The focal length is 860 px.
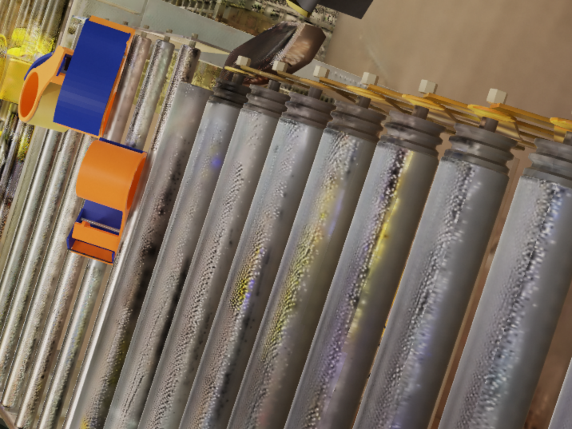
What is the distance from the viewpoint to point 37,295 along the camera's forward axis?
1.21m

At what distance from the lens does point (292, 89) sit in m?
1.59

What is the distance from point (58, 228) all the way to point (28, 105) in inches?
7.58

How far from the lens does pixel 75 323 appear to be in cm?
109.7

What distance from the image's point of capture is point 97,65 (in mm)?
1106

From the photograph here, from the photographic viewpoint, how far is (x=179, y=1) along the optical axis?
1.93 m

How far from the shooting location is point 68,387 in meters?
1.11

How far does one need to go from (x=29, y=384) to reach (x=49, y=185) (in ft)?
0.93

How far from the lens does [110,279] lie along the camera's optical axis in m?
1.03

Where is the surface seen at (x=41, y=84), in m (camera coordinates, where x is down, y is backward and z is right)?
(-0.179, -1.176, -0.335)

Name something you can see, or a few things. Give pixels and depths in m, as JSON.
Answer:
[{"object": "metal roller", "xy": [88, 295], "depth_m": 1.093}]

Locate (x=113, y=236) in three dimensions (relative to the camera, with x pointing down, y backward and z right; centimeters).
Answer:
(2.6, -103.6, -20.7)

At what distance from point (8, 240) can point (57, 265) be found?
197mm

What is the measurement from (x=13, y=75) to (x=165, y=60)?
14.46 inches

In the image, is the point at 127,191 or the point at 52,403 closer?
the point at 127,191

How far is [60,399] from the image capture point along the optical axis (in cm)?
111.0
